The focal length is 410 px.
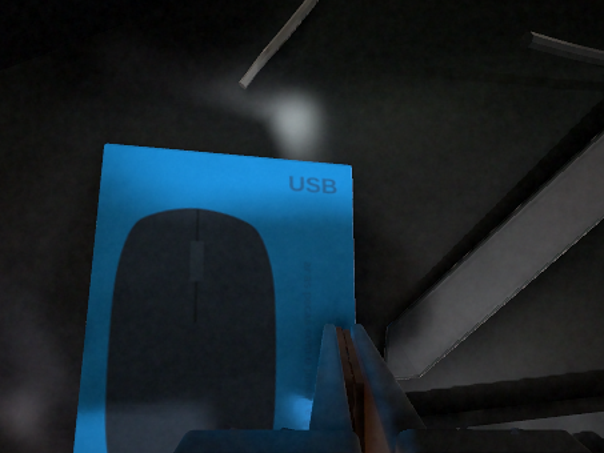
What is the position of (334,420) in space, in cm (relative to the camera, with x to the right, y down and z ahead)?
(0.6, 3.6, 7.4)

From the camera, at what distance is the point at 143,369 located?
0.14m

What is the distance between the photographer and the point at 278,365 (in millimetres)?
140

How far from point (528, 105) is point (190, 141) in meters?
0.17

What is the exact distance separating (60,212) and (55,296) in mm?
42

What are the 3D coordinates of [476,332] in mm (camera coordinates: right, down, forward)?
(78, 47, 176)

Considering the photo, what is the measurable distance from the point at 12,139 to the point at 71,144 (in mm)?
33

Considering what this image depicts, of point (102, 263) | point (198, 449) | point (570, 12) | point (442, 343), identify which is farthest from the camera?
point (570, 12)

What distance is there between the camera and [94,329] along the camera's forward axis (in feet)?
0.45

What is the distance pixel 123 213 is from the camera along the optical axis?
14.7 centimetres

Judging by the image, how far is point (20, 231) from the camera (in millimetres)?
208

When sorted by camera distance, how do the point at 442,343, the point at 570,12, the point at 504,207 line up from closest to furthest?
the point at 442,343, the point at 504,207, the point at 570,12

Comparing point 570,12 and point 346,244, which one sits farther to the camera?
point 570,12

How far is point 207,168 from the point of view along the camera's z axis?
15.5 centimetres

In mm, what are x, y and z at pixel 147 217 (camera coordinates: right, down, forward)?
(-55, -3, 148)

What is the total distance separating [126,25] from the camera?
0.23m

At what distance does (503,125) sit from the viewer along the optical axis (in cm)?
19.7

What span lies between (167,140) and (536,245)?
0.598 ft

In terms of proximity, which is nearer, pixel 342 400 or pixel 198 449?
pixel 198 449

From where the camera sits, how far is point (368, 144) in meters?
0.20

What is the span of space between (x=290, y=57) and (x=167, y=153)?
0.10 meters

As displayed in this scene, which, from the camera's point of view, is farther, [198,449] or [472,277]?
[472,277]

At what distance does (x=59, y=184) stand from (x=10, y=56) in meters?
0.16
